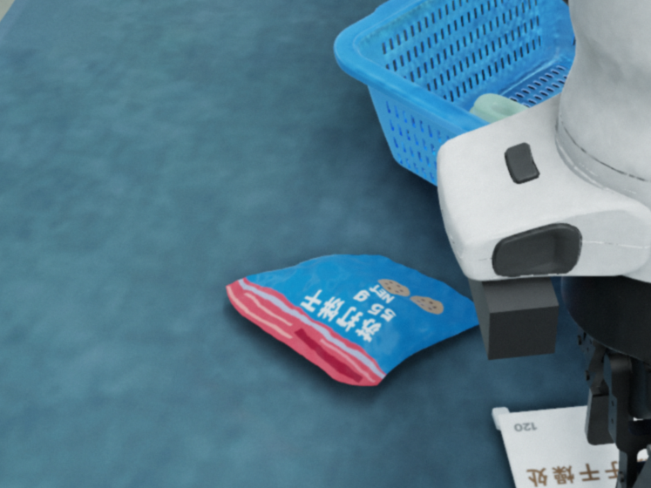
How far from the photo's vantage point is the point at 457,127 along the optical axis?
0.665 meters

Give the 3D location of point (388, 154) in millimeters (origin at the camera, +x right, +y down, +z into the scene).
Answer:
(46, -66, 814)

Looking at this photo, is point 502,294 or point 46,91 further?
point 46,91

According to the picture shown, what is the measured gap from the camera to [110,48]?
932 millimetres

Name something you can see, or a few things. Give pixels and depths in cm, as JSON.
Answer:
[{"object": "blue basket", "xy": [556, 54], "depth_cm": 88.7}]

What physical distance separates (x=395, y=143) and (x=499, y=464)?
25.4 centimetres

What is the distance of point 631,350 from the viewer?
17.07 inches

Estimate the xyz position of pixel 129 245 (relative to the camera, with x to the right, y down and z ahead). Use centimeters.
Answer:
(-13.4, 0.1, 75.3)

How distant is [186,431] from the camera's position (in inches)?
24.98

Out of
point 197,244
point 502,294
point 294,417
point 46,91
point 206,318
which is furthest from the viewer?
point 46,91

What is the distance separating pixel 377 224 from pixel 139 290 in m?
0.168

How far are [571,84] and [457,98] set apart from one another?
17.48 inches

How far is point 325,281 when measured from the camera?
2.246 ft

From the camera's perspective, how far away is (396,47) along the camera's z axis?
0.771 metres

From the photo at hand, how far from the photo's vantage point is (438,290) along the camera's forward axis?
2.299ft

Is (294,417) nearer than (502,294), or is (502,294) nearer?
(502,294)

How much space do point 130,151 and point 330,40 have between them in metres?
0.207

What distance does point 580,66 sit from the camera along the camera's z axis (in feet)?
1.251
